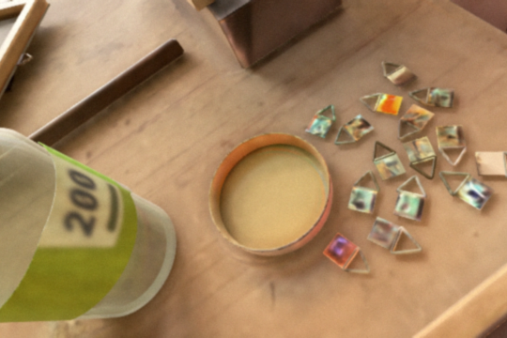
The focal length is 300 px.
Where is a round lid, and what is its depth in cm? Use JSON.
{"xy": [261, 213], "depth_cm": 18.5}
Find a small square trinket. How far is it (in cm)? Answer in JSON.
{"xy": [485, 167], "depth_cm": 16.5}
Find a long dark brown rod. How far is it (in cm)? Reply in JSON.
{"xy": [153, 65], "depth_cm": 25.4}
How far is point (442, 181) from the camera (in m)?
0.169
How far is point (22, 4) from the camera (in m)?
0.325
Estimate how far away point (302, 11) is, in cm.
23.0
